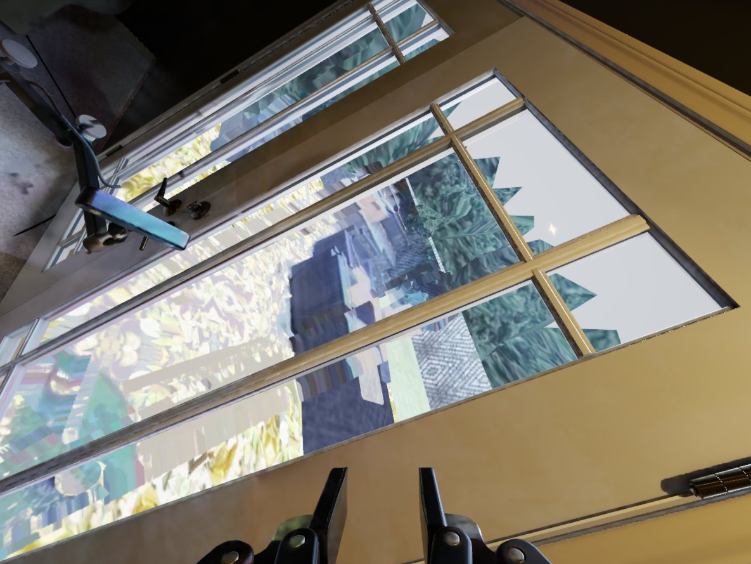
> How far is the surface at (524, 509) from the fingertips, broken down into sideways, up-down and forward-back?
13.6 centimeters right, 14.1 centimeters down and 18.8 centimeters forward to reach the surface at (524, 509).
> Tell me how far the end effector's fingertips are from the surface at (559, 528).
Looks like 27.7 centimeters.
